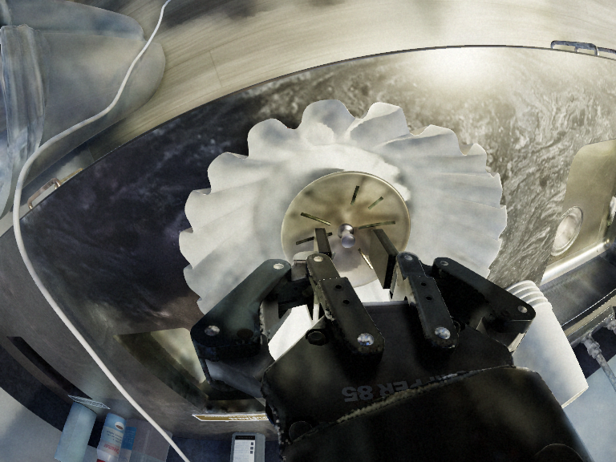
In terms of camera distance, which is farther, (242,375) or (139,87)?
(139,87)

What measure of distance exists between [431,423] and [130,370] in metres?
0.437

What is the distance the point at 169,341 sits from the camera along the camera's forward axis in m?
0.406

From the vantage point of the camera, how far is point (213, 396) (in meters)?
0.473

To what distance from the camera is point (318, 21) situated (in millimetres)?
730

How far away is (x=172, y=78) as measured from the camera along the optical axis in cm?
80.0

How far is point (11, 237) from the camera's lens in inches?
7.07

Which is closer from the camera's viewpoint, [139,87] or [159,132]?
[159,132]

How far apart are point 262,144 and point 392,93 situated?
0.295 feet

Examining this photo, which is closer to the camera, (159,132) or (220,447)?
(159,132)

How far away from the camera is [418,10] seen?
69.5cm

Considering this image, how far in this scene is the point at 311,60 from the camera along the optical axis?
807mm

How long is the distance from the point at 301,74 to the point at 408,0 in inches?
38.48

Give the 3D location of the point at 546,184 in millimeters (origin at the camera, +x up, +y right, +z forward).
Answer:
(42, 214, 176)

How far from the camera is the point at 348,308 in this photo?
86mm

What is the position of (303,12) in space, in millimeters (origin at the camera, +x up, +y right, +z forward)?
(735, -15, 711)

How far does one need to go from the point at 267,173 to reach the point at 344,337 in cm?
10.9
